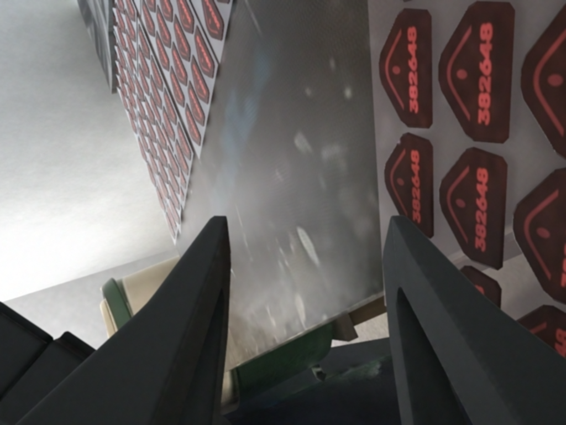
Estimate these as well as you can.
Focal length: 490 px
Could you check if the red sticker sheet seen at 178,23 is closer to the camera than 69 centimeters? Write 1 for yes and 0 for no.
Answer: 1
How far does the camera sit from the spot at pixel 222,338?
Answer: 9.8 centimeters.
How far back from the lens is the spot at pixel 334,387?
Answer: 100.9 centimeters.
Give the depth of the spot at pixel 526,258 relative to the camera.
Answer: 13.9 centimeters.
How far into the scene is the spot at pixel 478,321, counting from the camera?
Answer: 6.8 centimeters.
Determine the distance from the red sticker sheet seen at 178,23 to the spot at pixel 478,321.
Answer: 35.8 centimeters.
